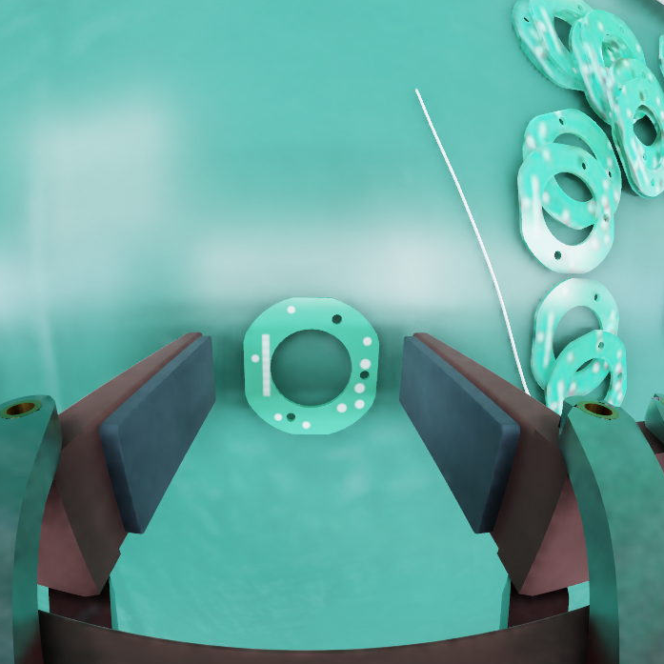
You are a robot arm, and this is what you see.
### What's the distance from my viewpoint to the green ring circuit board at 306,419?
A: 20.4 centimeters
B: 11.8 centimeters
B

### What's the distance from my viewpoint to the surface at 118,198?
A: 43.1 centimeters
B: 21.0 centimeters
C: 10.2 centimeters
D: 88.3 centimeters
C

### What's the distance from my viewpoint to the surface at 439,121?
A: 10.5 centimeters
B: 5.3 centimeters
A

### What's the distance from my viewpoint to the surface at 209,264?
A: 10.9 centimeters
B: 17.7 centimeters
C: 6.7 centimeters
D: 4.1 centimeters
A

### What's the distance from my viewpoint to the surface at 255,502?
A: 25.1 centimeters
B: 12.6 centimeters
B

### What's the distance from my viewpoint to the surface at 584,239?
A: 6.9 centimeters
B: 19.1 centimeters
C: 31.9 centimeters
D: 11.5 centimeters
D

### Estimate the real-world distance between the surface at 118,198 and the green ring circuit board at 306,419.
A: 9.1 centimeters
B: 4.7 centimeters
A

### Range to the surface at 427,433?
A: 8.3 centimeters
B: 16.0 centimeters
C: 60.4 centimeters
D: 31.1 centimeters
A

